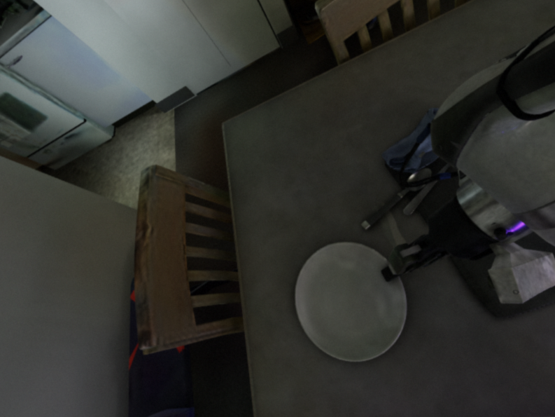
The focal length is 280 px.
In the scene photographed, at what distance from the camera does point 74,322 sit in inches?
42.49

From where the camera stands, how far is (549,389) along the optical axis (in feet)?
1.299

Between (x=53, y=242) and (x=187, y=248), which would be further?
(x=53, y=242)

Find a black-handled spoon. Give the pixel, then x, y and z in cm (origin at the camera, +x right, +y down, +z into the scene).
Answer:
(376,216), at (19.1, 1.5, 55.2)

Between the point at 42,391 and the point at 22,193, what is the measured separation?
69.0 cm

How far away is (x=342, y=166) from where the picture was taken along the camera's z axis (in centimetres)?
62.9

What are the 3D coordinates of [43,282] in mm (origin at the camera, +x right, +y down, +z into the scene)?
(-850, 267, 1023)

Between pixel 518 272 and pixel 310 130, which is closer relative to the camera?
pixel 518 272

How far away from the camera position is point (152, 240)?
2.043ft

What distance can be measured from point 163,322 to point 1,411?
73.6 cm

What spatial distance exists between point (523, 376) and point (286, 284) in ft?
1.251

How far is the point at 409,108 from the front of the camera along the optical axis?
1.995 feet

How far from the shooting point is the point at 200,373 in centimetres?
142.1

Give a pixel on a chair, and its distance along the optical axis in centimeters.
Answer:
(159, 311), 55.8 centimeters

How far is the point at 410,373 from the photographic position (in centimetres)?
46.3

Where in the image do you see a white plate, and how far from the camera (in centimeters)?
[339,287], 53.3 centimeters

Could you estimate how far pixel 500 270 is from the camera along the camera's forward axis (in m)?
0.308

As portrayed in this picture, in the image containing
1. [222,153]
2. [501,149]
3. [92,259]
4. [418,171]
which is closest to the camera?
[501,149]

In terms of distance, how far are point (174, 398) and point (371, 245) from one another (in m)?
0.887

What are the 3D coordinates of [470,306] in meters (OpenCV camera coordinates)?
(0.305, 0.154, 0.458)
